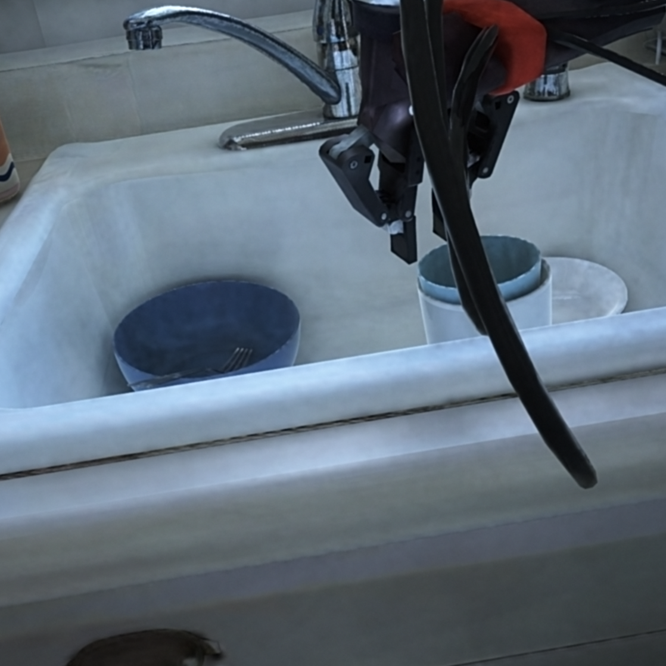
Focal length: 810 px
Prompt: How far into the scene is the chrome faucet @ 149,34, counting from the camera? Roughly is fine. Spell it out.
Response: fifty-seven centimetres

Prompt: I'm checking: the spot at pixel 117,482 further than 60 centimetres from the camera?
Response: no

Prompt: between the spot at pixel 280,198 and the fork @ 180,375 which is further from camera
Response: the spot at pixel 280,198

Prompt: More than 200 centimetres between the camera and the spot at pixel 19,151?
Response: no

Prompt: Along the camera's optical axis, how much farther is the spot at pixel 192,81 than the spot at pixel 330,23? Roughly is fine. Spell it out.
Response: thirteen centimetres

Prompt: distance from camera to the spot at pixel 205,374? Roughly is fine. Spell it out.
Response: seventy-eight centimetres

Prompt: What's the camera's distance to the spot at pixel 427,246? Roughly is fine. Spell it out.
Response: eighty-three centimetres

